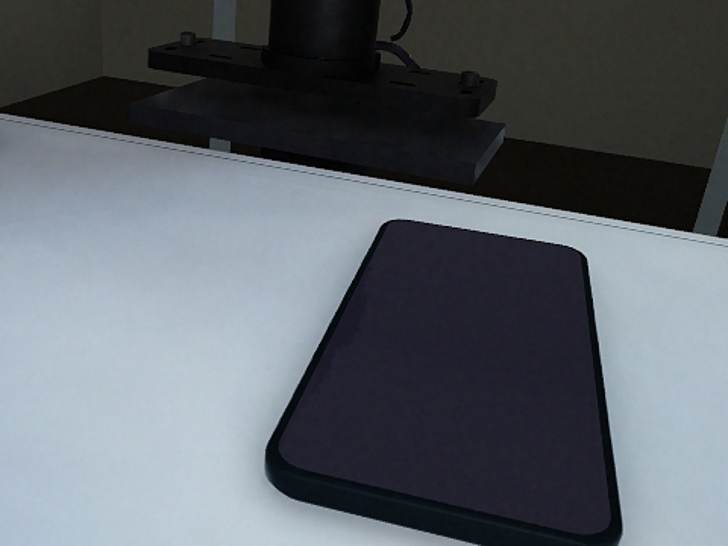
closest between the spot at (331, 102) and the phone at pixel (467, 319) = The phone at pixel (467, 319)
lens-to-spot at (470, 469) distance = 17.8 cm
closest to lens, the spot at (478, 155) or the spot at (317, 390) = The spot at (317, 390)
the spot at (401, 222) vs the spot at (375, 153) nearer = The spot at (401, 222)
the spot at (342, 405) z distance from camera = 19.5 cm
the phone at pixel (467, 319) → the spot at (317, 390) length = 6.4 cm
